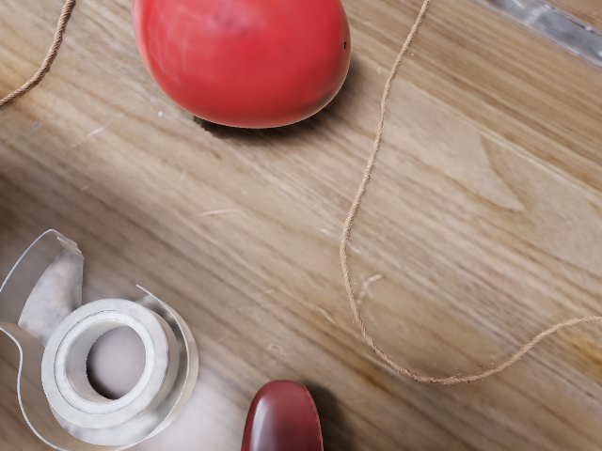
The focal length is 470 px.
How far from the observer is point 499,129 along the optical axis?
8.76 inches

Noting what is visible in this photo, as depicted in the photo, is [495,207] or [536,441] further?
[495,207]

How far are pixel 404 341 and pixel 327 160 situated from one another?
0.09 metres

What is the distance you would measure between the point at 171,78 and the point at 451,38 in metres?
0.14

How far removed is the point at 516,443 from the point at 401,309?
0.07 meters

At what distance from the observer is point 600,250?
0.21m

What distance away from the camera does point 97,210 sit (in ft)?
0.67

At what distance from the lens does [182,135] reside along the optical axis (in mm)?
216

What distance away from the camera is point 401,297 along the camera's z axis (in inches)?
7.74

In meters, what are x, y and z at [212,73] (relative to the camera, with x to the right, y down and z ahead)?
(-0.032, -0.055, 0.169)

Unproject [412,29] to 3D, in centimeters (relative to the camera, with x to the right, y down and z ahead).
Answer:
(5.6, -9.9, 23.6)

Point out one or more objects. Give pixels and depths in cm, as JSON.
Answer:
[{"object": "tape roll", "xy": [50, 304], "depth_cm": 18.9}]

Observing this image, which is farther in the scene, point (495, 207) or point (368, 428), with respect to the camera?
point (495, 207)

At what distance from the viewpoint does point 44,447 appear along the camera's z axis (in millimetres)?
175

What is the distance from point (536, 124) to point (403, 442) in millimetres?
157

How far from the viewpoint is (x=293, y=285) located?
19.7 centimetres

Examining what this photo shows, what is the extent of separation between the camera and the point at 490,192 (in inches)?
8.36

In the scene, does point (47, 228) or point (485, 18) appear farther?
point (485, 18)
